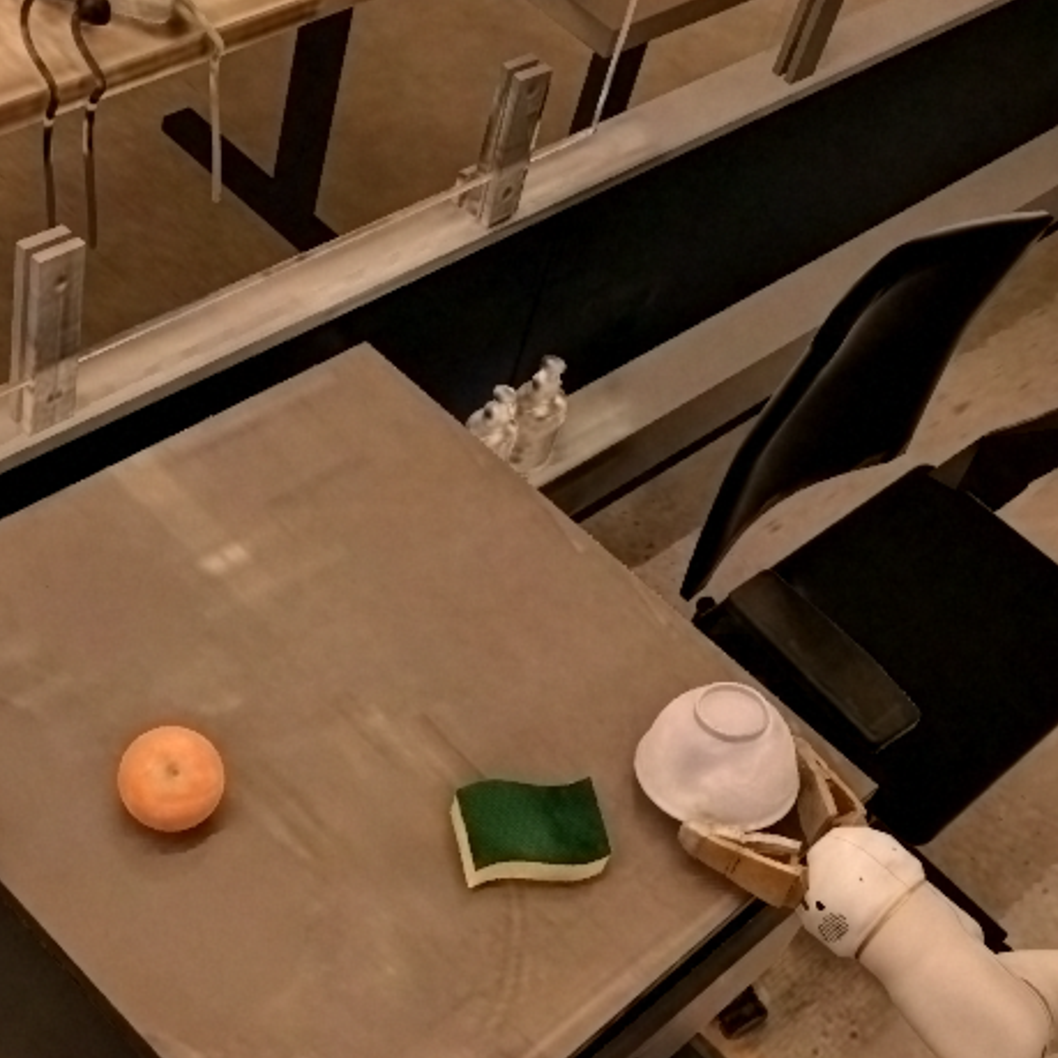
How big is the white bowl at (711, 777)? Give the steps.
Physical size ≈ 12.1 cm
Edge pixels: (666, 707), (779, 820)
Size in pixels = √((779 - 666)² + (820 - 707)²) = 160 px
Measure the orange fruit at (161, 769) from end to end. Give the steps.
Physical size ≈ 7.5 cm
Edge pixels: (133, 741), (208, 815)
Size in pixels = √((208 - 133)² + (815 - 741)²) = 105 px
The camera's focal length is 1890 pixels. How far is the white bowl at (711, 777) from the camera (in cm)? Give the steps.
Depth = focal length · physical size / size in pixels = 1890 · 12.1 / 160 = 142.9 cm
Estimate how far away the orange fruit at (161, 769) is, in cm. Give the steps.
Depth = focal length · physical size / size in pixels = 1890 · 7.5 / 105 = 135.0 cm
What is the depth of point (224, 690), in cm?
146.0
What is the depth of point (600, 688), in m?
1.548
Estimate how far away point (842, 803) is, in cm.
146.8
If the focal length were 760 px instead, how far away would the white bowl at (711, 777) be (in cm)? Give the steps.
Depth = focal length · physical size / size in pixels = 760 · 12.1 / 160 = 57.5 cm
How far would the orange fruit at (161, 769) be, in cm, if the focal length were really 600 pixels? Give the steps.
Depth = focal length · physical size / size in pixels = 600 · 7.5 / 105 = 42.9 cm
